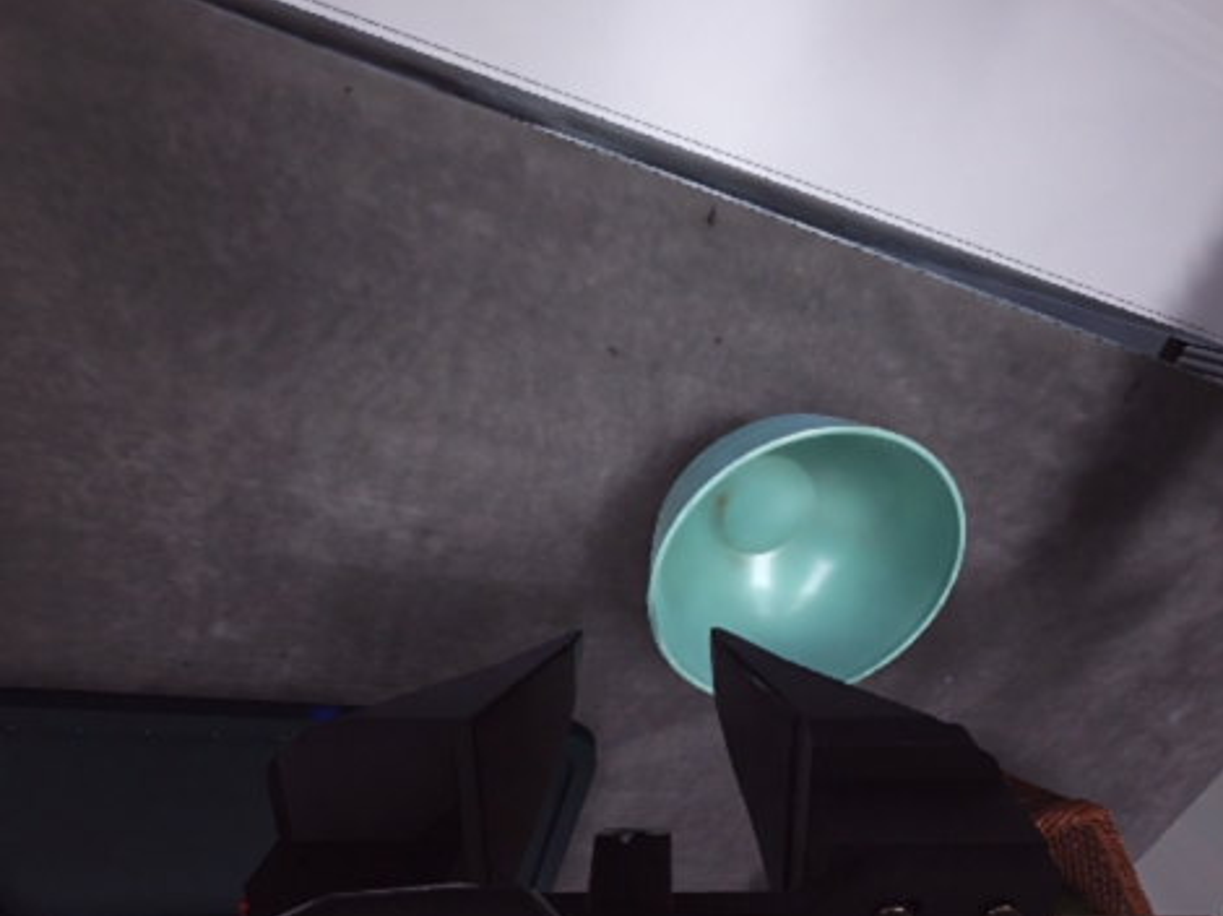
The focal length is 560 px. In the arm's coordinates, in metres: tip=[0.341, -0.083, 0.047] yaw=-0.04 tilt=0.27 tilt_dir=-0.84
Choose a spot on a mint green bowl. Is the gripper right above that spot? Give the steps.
Mint green bowl: at (815, 519)
Going straight down, the gripper lands at: (615, 493)
Error right in the image ≈ 0.091 m
Error up in the image ≈ -0.019 m
Image right, in the arm's axes = (cos(yaw), sin(yaw)) = (cos(-0.04), sin(-0.04)) = (0.999, -0.040)
Image up, in the arm's axes = (-sin(yaw), cos(yaw)) = (0.040, 0.999)
Move = error right × image right + error up × image up = 0.091 × (0.999, -0.040) + (-0.019) × (0.040, 0.999) = (0.090, -0.023) m
Target = tip + move = (0.341, -0.083) + (0.090, -0.023) = (0.431, -0.106) m
Length of the move = √(0.090² + (-0.023)²) = 0.093 m
Lined up (within 0.02 m)? 0.093 ≥ 0.02, so no
